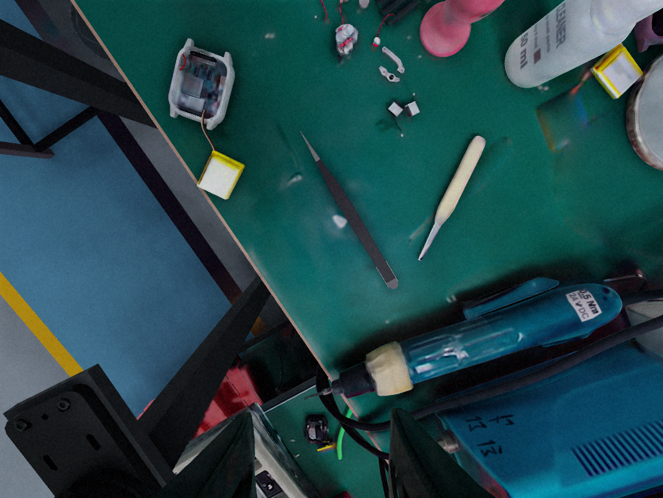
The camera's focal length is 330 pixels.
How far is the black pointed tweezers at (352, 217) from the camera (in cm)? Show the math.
Real size ≈ 13.5 cm
Edge pixels: (300, 131), (395, 288)
Size in the image = √((395 - 300)² + (288 - 131)²) = 184 px
Depth = focal length × real size / size in the image = 330 × 13.5 / 184 = 24.2 cm
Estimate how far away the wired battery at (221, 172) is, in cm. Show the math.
Real size ≈ 2.8 cm
Edge pixels: (212, 193), (229, 157)
Size in the image = √((229 - 212)² + (193 - 157)²) = 40 px
Depth = focal length × real size / size in the image = 330 × 2.8 / 40 = 23.1 cm
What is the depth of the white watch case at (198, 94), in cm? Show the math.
Real size ≈ 4.4 cm
Edge pixels: (192, 119), (209, 52)
Size in the image = √((209 - 192)² + (119 - 52)²) = 69 px
Depth = focal length × real size / size in the image = 330 × 4.4 / 69 = 21.0 cm
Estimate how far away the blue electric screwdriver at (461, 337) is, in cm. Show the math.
Real size ≈ 20.2 cm
Edge pixels: (339, 374), (615, 291)
Size in the image = √((615 - 339)² + (374 - 291)²) = 288 px
Depth = focal length × real size / size in the image = 330 × 20.2 / 288 = 23.1 cm
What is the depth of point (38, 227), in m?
0.989
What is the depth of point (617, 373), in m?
0.219
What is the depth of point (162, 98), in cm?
22.9
